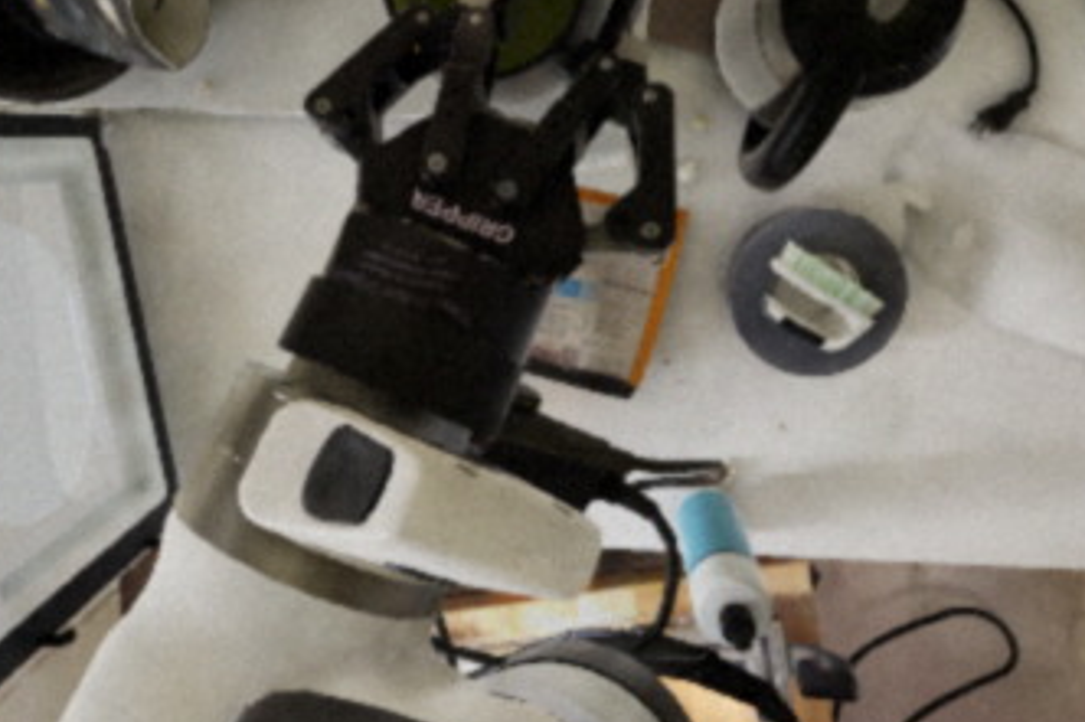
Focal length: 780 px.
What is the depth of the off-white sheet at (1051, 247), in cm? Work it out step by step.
Real size ≈ 17.0 cm
Edge pixels: (1026, 336), (1078, 155)
Size in pixels = √((1078 - 1026)² + (336 - 155)²) = 188 px
Depth = focal length · real size / size in pixels = 780 · 17.0 / 188 = 70.5 cm
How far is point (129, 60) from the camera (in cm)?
38.3
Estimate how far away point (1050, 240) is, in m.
0.704
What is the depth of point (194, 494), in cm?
21.8
